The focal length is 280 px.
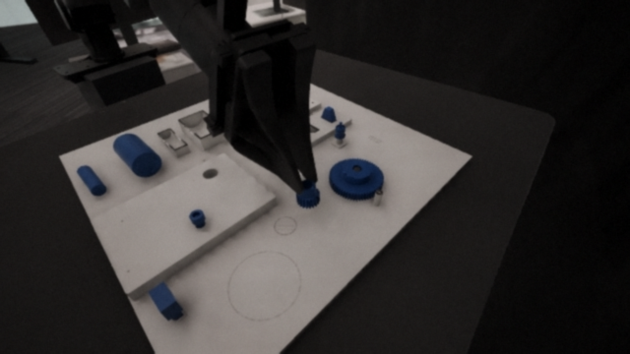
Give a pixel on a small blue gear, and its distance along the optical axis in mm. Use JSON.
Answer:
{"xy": [309, 198], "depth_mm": 259}

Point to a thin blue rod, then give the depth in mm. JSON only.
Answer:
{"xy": [88, 179], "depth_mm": 319}

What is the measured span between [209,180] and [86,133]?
25.9 centimetres

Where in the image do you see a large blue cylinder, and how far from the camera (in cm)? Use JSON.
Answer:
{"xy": [135, 151], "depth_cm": 32.6}

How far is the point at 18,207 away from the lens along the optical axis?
31.7cm

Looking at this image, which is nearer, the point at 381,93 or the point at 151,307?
the point at 151,307

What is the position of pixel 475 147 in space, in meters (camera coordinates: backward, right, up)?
(-0.389, 0.221, 0.041)

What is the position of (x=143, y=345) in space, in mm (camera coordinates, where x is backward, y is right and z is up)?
(-214, -130, -128)

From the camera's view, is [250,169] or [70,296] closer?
[70,296]

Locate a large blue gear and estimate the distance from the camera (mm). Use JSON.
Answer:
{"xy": [352, 186], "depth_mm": 313}

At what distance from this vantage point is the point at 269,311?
0.740 ft

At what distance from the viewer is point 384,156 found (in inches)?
14.40

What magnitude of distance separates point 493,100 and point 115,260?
570mm

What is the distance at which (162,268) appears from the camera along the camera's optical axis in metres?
0.238

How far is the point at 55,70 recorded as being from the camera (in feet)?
1.897

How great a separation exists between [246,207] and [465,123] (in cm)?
35.1

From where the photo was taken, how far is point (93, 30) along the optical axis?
0.574 m

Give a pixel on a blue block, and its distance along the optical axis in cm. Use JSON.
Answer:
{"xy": [157, 293], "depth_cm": 21.0}

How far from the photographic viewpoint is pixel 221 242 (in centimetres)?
27.2

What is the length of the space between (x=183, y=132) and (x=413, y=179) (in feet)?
1.060

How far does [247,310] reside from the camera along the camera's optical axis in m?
0.226
